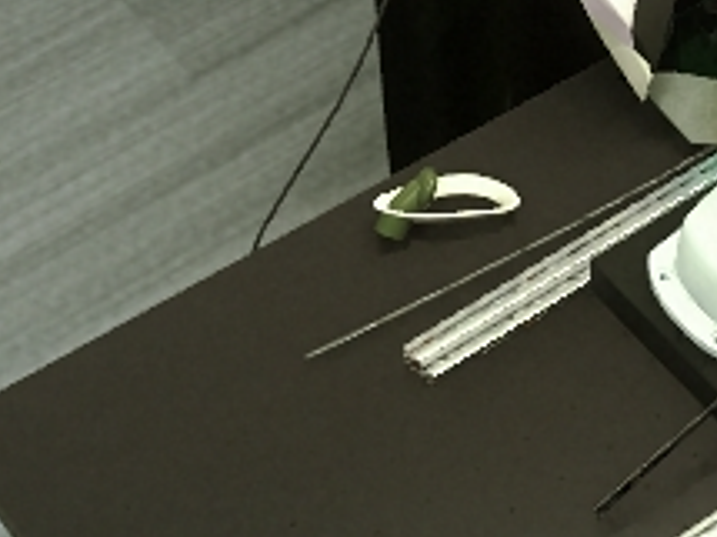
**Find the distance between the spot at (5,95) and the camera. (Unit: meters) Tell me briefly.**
Depth: 3.7 m.

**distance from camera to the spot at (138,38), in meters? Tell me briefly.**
Around 3.7 m.

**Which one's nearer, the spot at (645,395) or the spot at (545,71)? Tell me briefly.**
Closer: the spot at (645,395)

